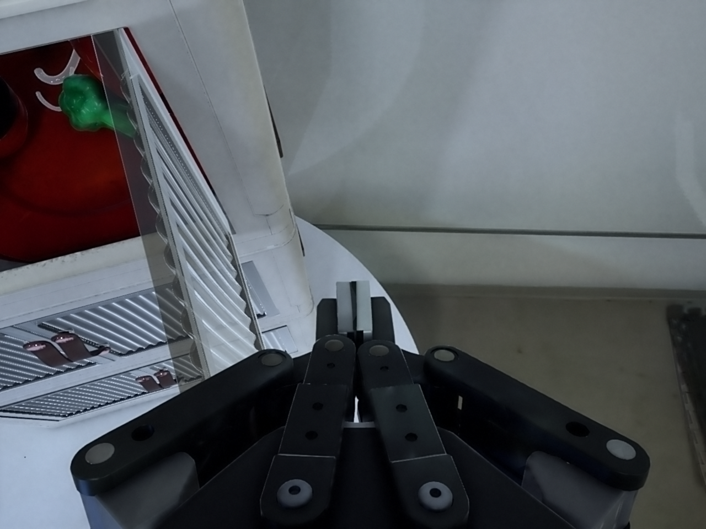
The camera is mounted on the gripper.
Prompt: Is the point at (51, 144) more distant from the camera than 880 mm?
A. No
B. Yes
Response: A.

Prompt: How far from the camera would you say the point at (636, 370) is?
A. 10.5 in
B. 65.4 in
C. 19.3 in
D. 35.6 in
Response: B.

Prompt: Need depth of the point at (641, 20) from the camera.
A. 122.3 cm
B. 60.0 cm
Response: B.

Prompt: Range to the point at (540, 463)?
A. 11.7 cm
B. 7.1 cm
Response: A.

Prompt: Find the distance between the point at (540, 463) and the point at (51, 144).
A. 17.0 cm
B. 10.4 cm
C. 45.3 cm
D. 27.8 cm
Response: C.

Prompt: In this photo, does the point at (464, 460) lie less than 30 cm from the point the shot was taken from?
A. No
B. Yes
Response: B.

